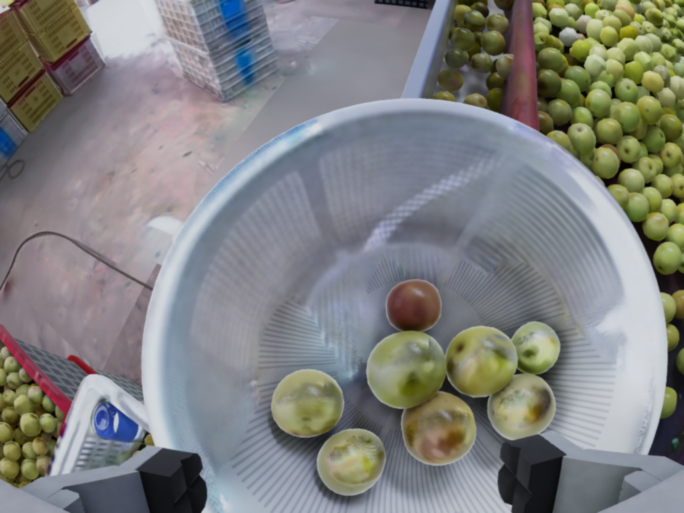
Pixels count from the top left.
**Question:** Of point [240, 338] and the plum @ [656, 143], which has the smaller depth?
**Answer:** point [240, 338]

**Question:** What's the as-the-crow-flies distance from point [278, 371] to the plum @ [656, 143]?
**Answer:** 48.6 cm

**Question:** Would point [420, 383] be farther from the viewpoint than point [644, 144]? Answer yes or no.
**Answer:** no

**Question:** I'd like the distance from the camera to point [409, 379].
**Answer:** 17.2 cm

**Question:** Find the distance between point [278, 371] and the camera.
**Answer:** 20.7 cm

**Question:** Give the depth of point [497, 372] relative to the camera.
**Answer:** 17.2 cm

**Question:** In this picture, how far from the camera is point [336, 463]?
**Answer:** 15.7 cm

